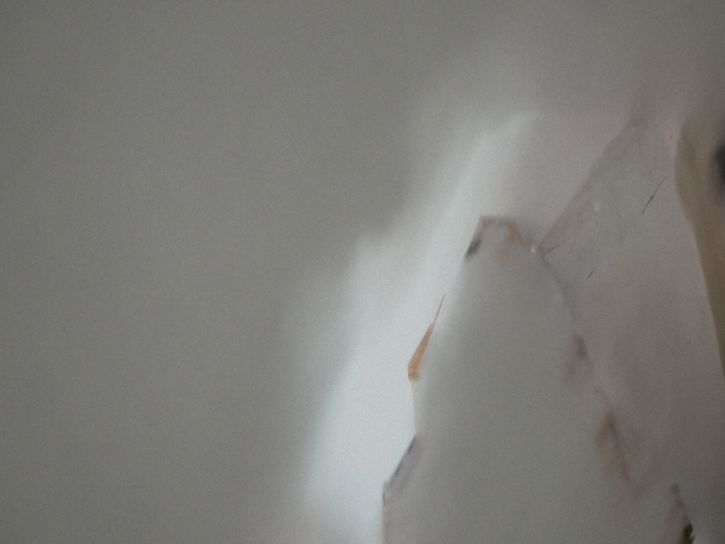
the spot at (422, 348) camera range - 8.8 feet
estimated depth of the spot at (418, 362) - 8.7 feet
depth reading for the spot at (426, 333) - 8.8 feet
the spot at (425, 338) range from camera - 8.8 feet
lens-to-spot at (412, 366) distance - 8.7 feet
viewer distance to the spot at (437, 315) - 8.8 feet
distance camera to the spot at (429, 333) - 8.8 feet
